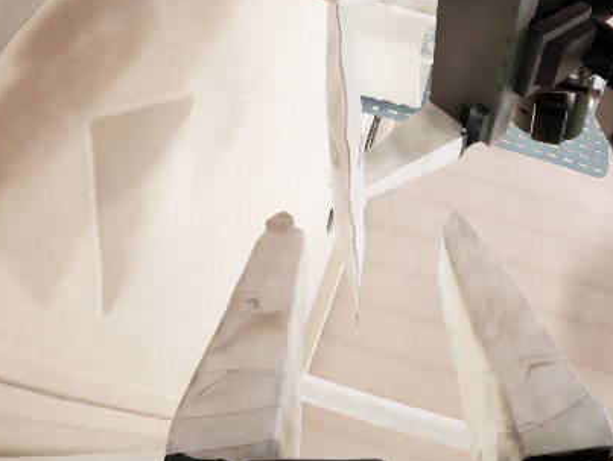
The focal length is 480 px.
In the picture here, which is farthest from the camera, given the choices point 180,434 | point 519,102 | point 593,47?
point 519,102

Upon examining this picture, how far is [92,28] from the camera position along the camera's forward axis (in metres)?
0.206

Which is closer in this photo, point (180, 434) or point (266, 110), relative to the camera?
point (180, 434)

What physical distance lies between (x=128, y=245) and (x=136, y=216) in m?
0.019

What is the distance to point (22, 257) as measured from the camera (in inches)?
7.92

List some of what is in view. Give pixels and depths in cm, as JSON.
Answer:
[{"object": "white packet", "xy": [338, 89], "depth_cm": 11.6}]

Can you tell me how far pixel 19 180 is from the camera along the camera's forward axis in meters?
0.190

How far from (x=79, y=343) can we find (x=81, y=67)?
0.155 metres

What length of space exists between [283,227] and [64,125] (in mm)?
149

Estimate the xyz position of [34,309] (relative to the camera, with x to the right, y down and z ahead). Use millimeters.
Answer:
(-140, 38, 215)

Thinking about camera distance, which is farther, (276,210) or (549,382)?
(276,210)

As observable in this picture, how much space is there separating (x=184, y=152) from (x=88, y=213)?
3.78 inches

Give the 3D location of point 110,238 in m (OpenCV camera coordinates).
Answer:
(-0.116, 0.003, 0.265)

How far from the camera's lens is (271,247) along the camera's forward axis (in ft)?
0.382

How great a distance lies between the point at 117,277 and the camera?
28.1 cm

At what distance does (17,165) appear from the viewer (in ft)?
0.613

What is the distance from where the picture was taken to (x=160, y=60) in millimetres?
266

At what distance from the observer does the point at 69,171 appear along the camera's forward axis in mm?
220
